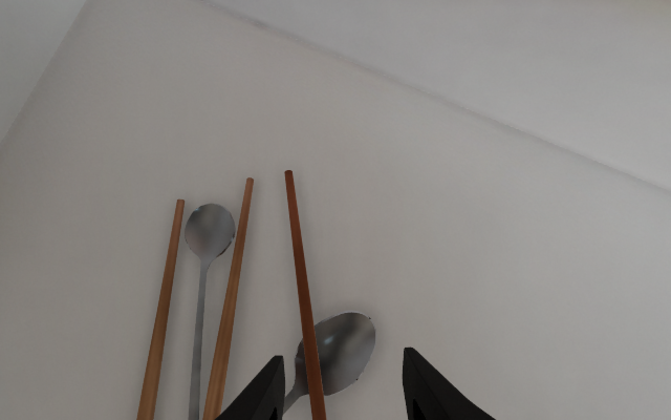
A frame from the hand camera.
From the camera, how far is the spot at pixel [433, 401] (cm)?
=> approximately 7.5 centimeters
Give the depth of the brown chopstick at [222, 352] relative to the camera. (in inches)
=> approximately 7.2 inches
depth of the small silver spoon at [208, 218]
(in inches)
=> approximately 8.0 inches
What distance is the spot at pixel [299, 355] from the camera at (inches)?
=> approximately 7.3 inches
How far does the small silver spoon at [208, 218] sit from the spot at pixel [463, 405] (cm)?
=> approximately 17.6 centimeters
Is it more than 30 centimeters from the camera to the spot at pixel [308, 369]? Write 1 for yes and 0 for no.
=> 0
